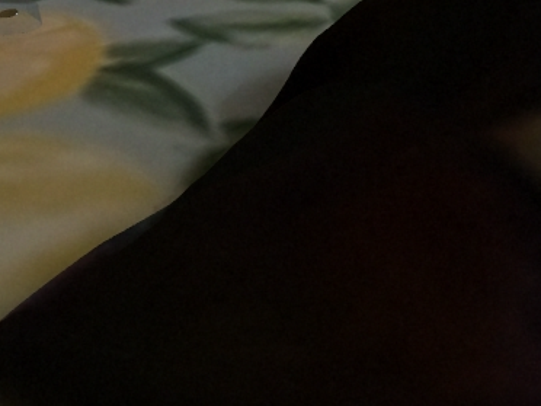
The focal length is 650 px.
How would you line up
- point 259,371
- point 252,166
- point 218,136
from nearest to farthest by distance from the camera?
point 259,371 < point 252,166 < point 218,136

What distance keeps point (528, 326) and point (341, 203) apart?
0.035 m

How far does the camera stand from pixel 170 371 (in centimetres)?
9.7

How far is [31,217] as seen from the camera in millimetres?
150

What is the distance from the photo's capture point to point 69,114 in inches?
7.11

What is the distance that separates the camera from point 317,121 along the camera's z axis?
0.447 feet

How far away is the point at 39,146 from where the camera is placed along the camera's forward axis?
0.169 m

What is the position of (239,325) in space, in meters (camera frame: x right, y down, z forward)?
(-0.005, 0.018, 0.100)

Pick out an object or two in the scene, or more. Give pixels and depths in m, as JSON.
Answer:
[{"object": "black cloth", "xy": [531, 211], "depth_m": 0.109}]

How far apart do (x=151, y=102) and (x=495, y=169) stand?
4.19 inches

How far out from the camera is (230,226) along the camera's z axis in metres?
0.110

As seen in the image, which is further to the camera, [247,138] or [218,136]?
[218,136]

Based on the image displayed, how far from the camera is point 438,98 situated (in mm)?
130

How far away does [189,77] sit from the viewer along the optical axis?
0.199 metres

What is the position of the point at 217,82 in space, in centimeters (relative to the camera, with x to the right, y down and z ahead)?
(-1.7, -3.7, 19.9)

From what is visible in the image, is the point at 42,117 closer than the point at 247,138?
No

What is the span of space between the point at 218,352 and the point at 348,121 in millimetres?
55

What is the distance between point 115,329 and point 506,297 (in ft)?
0.198
